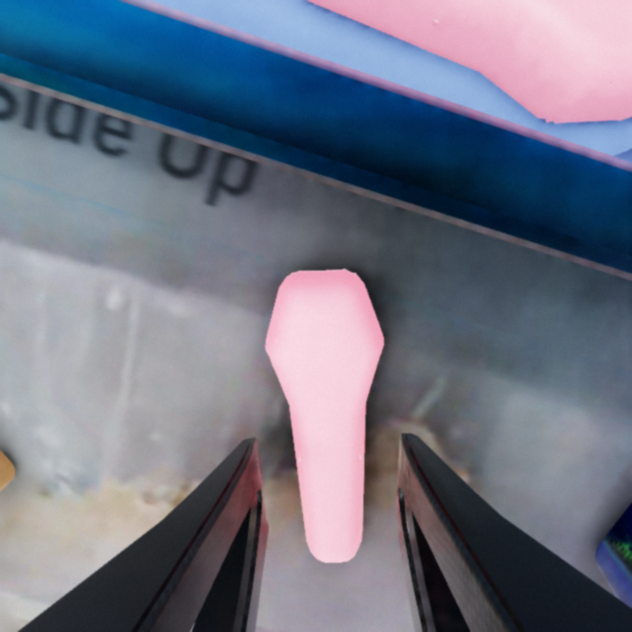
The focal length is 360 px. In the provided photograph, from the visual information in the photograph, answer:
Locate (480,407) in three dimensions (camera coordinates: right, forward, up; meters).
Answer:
(0.044, 0.096, -0.024)

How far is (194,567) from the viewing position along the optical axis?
4.9cm

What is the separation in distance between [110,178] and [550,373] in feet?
0.387

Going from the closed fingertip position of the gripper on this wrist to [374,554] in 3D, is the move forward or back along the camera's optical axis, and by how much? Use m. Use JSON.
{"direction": "forward", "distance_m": 0.018}

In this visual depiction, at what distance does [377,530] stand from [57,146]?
0.130 m

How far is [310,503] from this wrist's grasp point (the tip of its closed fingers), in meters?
0.013

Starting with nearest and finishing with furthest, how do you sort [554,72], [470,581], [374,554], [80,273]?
[470,581] < [554,72] < [80,273] < [374,554]

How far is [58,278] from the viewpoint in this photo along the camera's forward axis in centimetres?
9.0

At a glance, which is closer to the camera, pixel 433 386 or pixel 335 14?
pixel 335 14

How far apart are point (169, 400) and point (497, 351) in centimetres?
8.7

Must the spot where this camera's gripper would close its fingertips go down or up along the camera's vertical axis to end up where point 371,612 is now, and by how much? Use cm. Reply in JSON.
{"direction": "down", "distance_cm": 5.9}

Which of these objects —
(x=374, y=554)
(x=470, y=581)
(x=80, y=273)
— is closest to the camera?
(x=470, y=581)

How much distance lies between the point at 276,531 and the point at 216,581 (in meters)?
0.037

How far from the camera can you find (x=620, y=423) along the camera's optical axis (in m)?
0.097

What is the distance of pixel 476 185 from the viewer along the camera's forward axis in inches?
0.93

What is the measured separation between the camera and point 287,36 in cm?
7.3

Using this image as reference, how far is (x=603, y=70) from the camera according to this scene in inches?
2.52

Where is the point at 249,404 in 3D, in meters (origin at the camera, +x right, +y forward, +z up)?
(-0.018, 0.098, -0.024)

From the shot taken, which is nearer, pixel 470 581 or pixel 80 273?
pixel 470 581

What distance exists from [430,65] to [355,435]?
83mm

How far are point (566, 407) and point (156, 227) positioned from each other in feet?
0.374

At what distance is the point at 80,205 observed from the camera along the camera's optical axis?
8.5 cm

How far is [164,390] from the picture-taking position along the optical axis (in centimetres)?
9.7

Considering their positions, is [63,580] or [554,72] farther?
[63,580]

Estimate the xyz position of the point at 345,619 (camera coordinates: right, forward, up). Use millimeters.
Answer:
(9, 116, -98)

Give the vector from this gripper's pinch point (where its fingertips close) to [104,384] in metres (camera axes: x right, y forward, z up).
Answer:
(-0.059, 0.006, 0.018)

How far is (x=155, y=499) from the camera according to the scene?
4.18 inches
